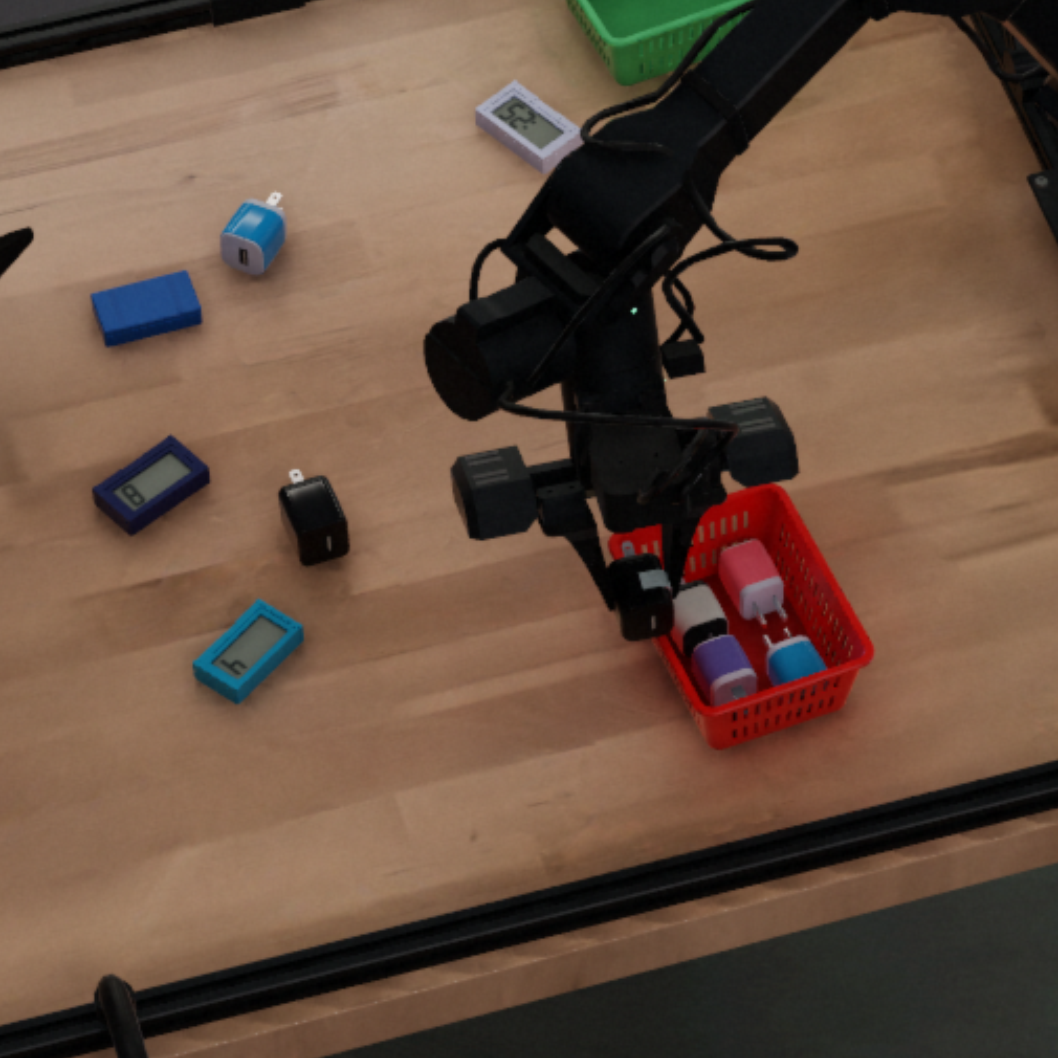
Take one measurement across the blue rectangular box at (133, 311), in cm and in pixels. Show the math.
Physical size ≈ 6.2 cm
Endpoints: (96, 321), (196, 296)
Apparent size = √((196 − 96)² + (321 − 296)²) = 103 px
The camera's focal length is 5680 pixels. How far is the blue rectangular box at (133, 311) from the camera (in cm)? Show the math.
Distance = focal length × physical size ÷ apparent size = 5680 × 6.2 ÷ 103 = 341.9 cm
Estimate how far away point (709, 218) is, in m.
3.000
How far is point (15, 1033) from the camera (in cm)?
308.0
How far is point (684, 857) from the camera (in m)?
3.146
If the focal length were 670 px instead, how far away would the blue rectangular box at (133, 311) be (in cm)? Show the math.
Distance = focal length × physical size ÷ apparent size = 670 × 6.2 ÷ 103 = 40.3 cm
